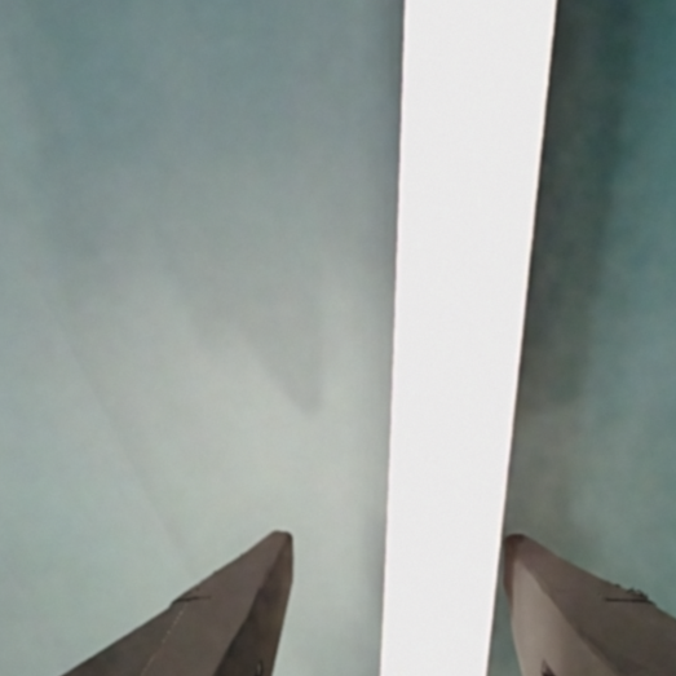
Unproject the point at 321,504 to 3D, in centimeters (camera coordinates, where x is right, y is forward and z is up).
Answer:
(-0.4, 17.7, -3.6)

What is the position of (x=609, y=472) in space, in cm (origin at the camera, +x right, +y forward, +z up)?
(5.7, 17.2, -2.8)

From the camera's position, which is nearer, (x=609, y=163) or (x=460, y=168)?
(x=460, y=168)

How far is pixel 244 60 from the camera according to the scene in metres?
0.140

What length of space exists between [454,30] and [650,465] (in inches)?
4.41

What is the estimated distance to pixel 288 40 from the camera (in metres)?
0.138

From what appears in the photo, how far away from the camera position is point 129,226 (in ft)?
0.500

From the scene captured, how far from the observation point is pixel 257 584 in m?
0.116

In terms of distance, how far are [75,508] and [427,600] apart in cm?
8.7

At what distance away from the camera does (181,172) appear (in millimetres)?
148

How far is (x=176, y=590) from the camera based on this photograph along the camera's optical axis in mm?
189

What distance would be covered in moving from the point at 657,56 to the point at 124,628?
0.166m

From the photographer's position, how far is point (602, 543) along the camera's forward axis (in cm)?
18.0

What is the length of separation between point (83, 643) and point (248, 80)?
5.42 inches

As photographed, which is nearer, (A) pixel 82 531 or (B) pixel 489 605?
(B) pixel 489 605

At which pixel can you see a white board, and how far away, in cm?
[458,319], 11.0 cm

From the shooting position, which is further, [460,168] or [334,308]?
[334,308]

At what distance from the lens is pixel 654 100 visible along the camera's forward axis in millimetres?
141
